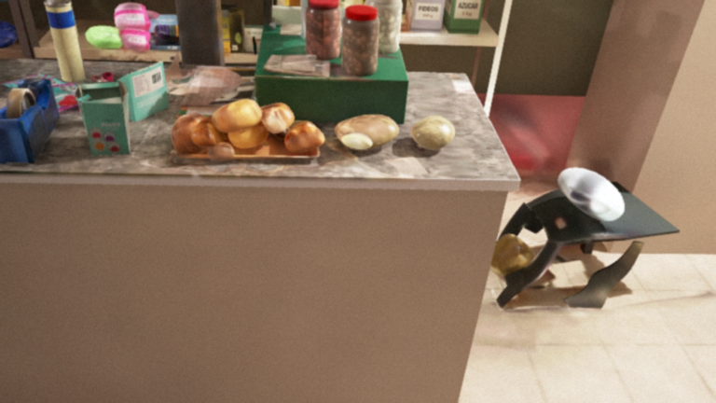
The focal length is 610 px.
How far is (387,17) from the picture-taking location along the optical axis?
1509 millimetres

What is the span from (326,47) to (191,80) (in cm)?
39.0

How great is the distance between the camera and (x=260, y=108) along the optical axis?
4.526ft

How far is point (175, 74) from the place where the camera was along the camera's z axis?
1673 mm

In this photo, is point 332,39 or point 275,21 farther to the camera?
point 275,21

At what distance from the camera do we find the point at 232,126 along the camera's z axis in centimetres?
130.6

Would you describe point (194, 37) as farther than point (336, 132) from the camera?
Yes

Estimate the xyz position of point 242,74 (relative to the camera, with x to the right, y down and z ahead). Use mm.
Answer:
(-313, -346, 1655)

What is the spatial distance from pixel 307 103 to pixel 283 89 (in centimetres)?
6.5

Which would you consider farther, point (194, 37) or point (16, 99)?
point (194, 37)

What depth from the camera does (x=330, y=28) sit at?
1466 millimetres

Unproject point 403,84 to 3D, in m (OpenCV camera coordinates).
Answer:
(0.107, -0.277, 1.443)

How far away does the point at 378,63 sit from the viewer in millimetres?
1515

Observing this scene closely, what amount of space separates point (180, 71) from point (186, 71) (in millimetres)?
31

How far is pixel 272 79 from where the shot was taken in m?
1.42

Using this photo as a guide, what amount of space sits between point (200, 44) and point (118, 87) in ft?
2.13

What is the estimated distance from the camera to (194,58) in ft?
6.48
